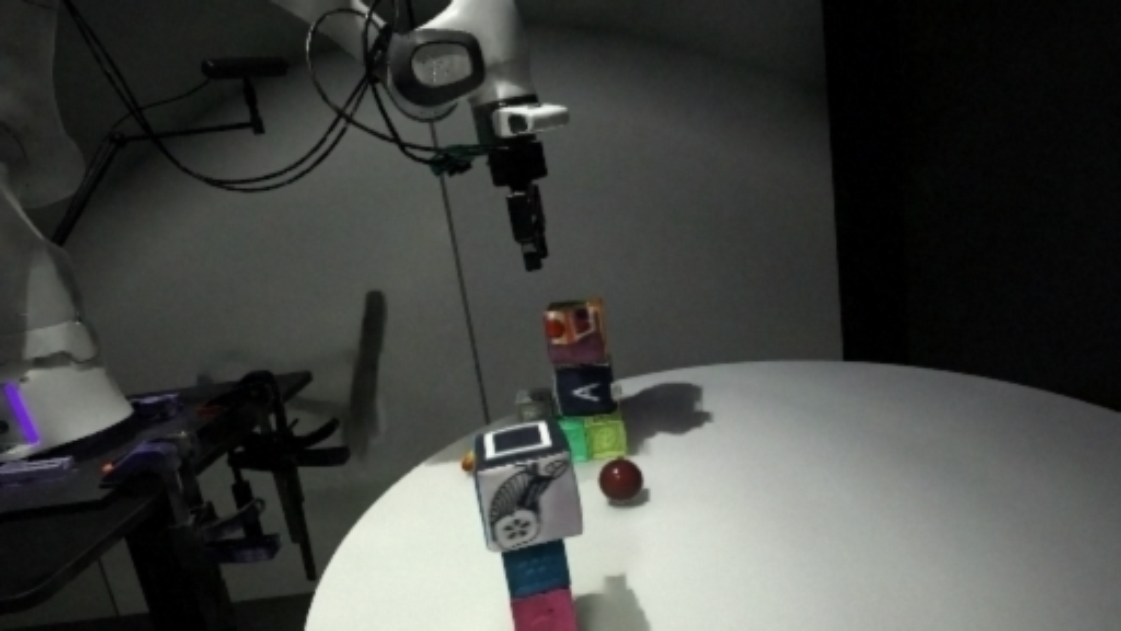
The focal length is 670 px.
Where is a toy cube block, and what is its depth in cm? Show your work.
Position in the image: (583, 336)
Endpoints: (571, 300), (579, 363)
Apparent size = sqrt((579 - 571)^2 + (363 - 300)^2) = 64 px
Real size ≈ 9.0 cm
Distance = focal length * real size / apparent size = 670 * 9.0 / 64 = 94.2 cm
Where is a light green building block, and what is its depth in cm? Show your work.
Position in the image: (609, 445)
Endpoints: (602, 416), (609, 457)
Apparent size = sqrt((609 - 602)^2 + (457 - 416)^2) = 42 px
Real size ≈ 5.8 cm
Distance = focal length * real size / apparent size = 670 * 5.8 / 42 = 92.5 cm
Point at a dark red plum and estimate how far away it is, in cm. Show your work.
Position in the image: (614, 485)
Endpoints: (598, 479), (643, 479)
Apparent size = 643 - 598 = 45 px
Real size ≈ 5.4 cm
Distance = focal length * real size / apparent size = 670 * 5.4 / 45 = 80.4 cm
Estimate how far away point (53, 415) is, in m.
0.79
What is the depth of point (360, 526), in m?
0.85
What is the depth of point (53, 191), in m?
0.84
